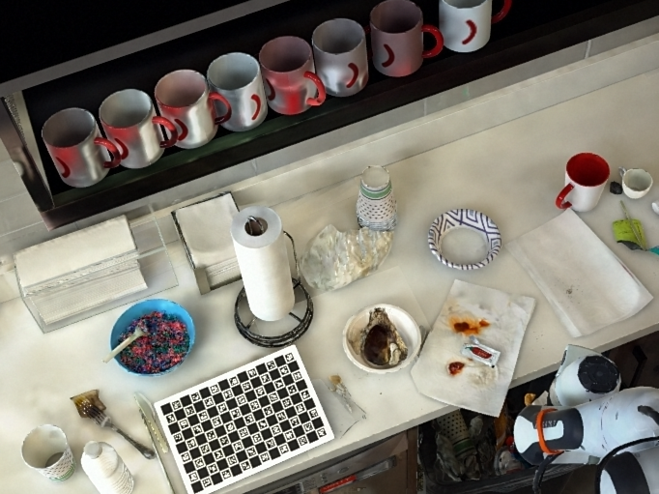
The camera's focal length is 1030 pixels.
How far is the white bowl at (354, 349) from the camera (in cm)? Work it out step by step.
Actual size ≈ 15.7 cm
Opposite edges: (342, 338), (421, 338)
Apparent size = 421 - 342 = 79 px
Distance = focal length * actual size / apparent size = 1030 * 15.7 / 79 = 204.7 cm
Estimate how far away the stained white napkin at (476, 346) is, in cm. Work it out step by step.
Actual size ≈ 17.9 cm
Opposite edges: (430, 331), (516, 359)
Apparent size = sqrt((516 - 430)^2 + (359 - 331)^2) = 90 px
Distance = focal length * actual size / apparent size = 1030 * 17.9 / 90 = 204.9 cm
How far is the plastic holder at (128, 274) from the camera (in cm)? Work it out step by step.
Actual size ≈ 30.6 cm
Opposite edges: (23, 301), (167, 250)
Apparent size = sqrt((167 - 23)^2 + (301 - 250)^2) = 153 px
Distance = focal length * actual size / apparent size = 1030 * 30.6 / 153 = 206.0 cm
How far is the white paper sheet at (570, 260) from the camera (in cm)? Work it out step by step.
Actual size ≈ 26.4 cm
Opposite edges: (543, 224), (615, 322)
Apparent size = sqrt((615 - 543)^2 + (322 - 224)^2) = 122 px
Distance = focal length * actual size / apparent size = 1030 * 26.4 / 122 = 222.9 cm
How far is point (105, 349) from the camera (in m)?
2.154
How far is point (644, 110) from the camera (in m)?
2.366
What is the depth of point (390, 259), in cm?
221.0
